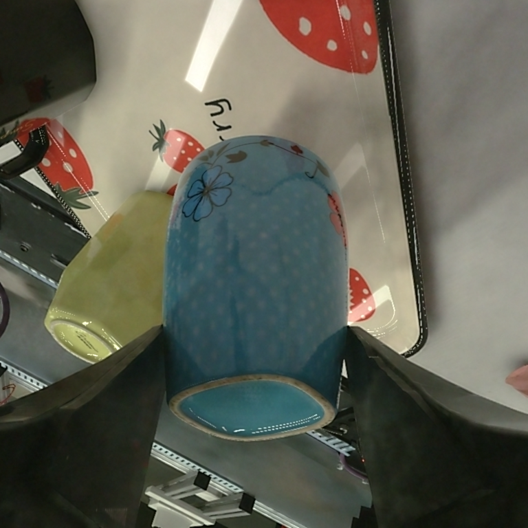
Does the blue mug located at (240, 296) fit in 29 mm of space side to side? Return a boolean.
Answer: False
Give me the longest visible dimension of the blue mug located at (240, 296).
Answer: 120 mm
